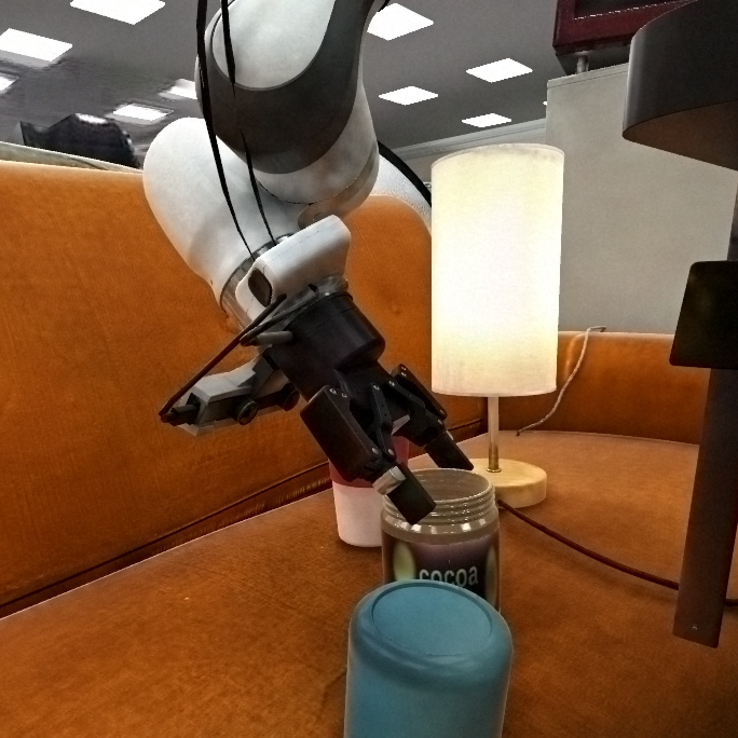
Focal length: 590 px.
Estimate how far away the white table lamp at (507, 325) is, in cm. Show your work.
Real size ~ 13.4 cm
Endpoints: (431, 325), (557, 325)
Apparent size = 557 - 431 = 126 px
Depth = focal length * real size / apparent size = 590 * 13.4 / 126 = 62.7 cm
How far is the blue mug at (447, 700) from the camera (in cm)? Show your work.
Real size ~ 7.7 cm
Endpoints: (346, 686), (504, 708)
Apparent size = sqrt((504 - 346)**2 + (708 - 686)**2) = 160 px
Depth = focal length * real size / apparent size = 590 * 7.7 / 160 = 28.4 cm
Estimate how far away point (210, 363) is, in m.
0.376
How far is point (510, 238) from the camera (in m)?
0.588
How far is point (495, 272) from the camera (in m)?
0.596
